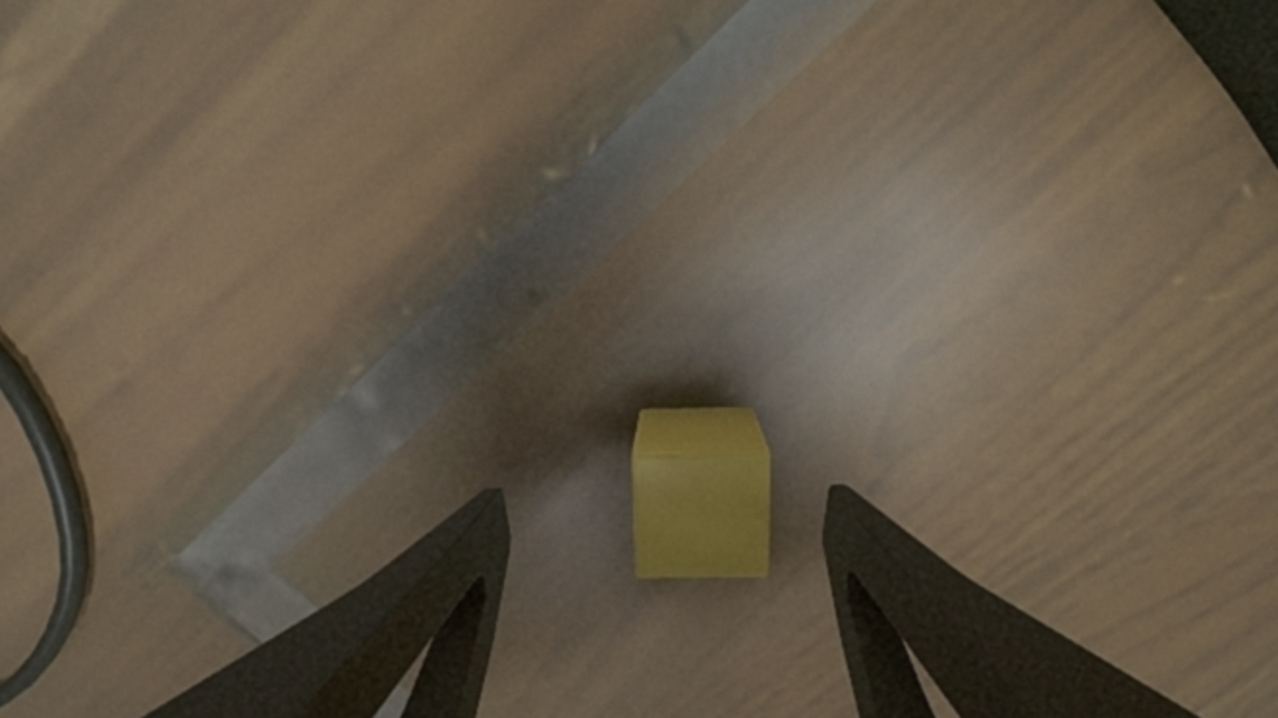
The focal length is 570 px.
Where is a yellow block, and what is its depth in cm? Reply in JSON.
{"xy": [709, 506], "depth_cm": 10.9}
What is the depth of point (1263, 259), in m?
0.125
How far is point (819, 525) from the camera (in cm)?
13.8
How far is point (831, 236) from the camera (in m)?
0.126
